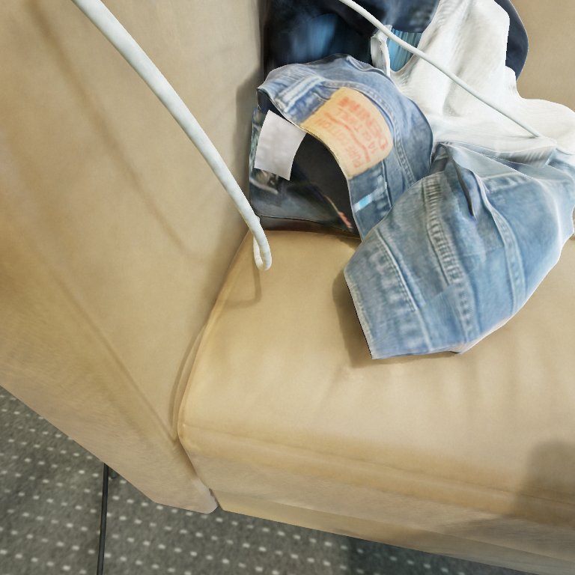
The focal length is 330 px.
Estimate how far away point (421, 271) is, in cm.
24.4
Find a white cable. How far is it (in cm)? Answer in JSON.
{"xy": [242, 204], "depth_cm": 15.5}
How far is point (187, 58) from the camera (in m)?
0.198
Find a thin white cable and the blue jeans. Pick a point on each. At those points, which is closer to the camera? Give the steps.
Thin white cable: pixel (408, 48), depth: about 28.4 cm
Blue jeans: pixel (468, 224), depth: about 24.2 cm
Compare the depths: 24.2 < 28.4
Answer: blue jeans
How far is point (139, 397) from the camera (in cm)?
21.1
